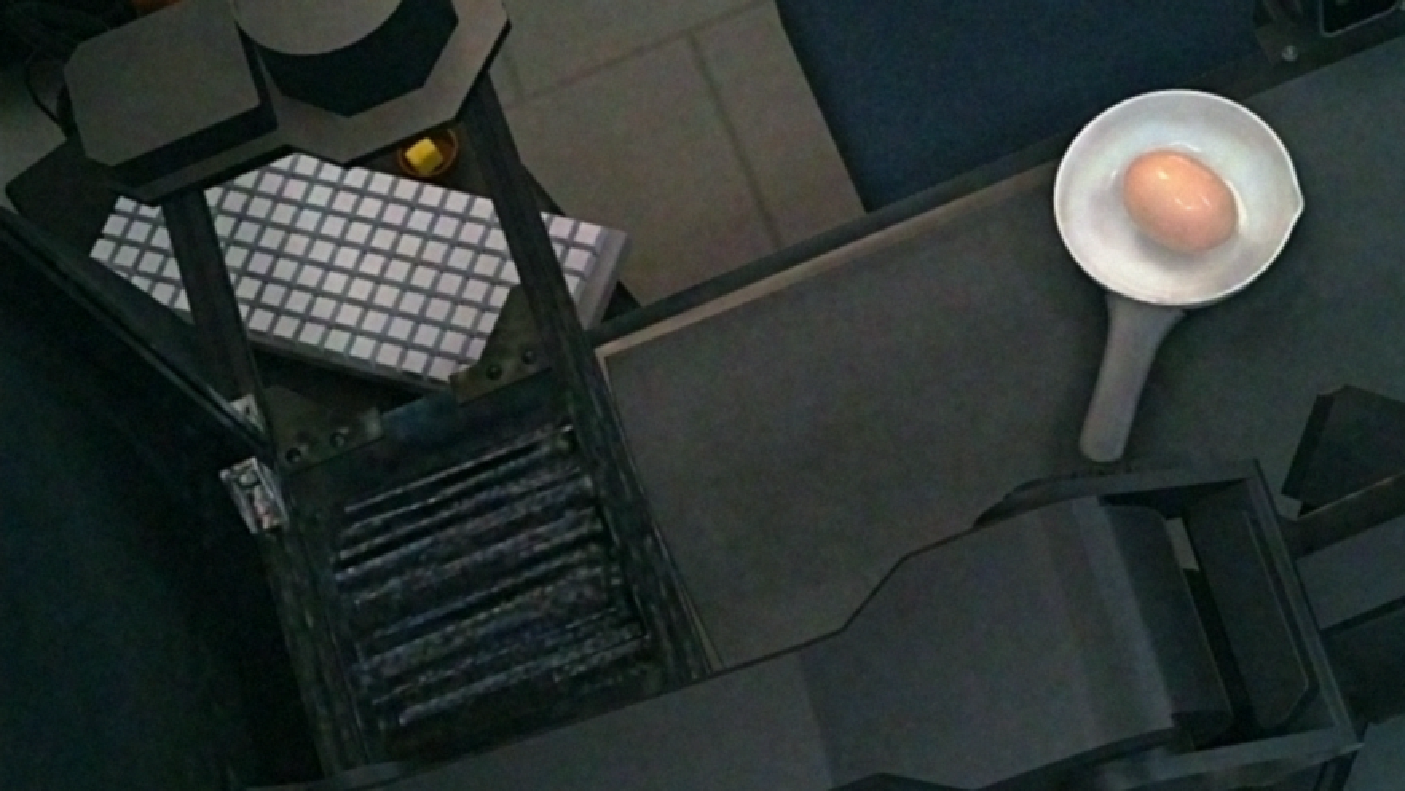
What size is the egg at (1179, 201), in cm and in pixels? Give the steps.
Physical span ≈ 6.0 cm
Edges: (1124, 174), (1235, 229)
Apparent span = √((1235 − 1124)² + (229 − 174)²) = 124 px
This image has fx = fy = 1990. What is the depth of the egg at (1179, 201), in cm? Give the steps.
Depth = focal length × physical span / apparent span = 1990 × 6.0 / 124 = 96.3 cm
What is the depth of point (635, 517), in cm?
96.4
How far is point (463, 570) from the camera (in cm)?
98.9
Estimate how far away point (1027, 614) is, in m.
0.458
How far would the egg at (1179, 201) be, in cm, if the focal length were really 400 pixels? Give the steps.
Depth = focal length × physical span / apparent span = 400 × 6.0 / 124 = 19.4 cm
